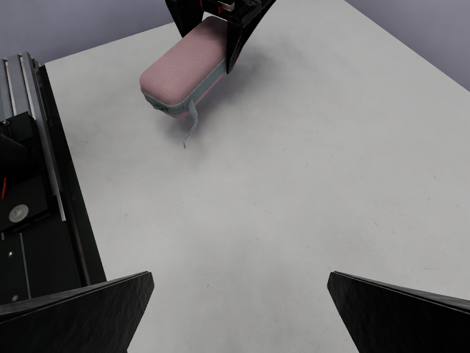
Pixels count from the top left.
| sideways and up-down gripper shift to the pink case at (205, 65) | 43 millimetres left, 110 millimetres up. |
| jaws-to-surface at (191, 122) translation | 81 millimetres left, 25 millimetres up, 294 millimetres forward. |
| sensor-to-pink case distance | 273 millimetres. |
| lateral and vertical fingertip move to the surface at (202, 56) | 47 millimetres left, 121 millimetres up. |
